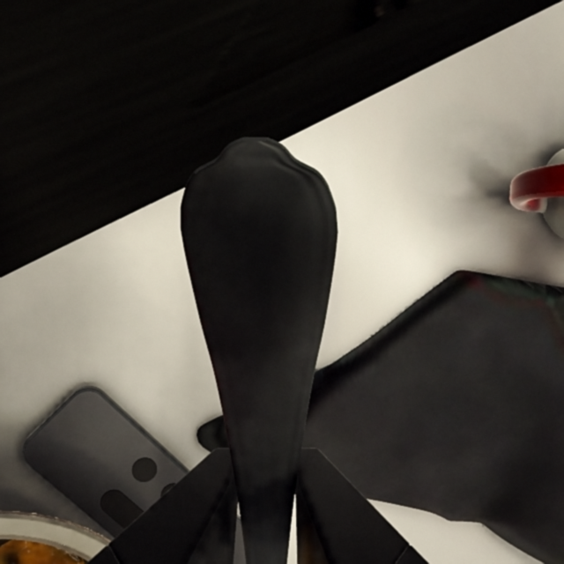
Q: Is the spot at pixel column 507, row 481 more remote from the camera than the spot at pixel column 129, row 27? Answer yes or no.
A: No.
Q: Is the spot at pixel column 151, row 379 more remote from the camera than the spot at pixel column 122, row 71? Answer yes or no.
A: No.
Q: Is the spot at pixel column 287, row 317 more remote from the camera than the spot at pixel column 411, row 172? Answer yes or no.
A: No.
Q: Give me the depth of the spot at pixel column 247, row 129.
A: 1.047 meters.
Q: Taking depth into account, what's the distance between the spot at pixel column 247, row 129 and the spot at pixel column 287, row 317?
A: 1.025 meters.
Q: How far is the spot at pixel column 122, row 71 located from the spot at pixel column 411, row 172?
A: 0.837 meters.
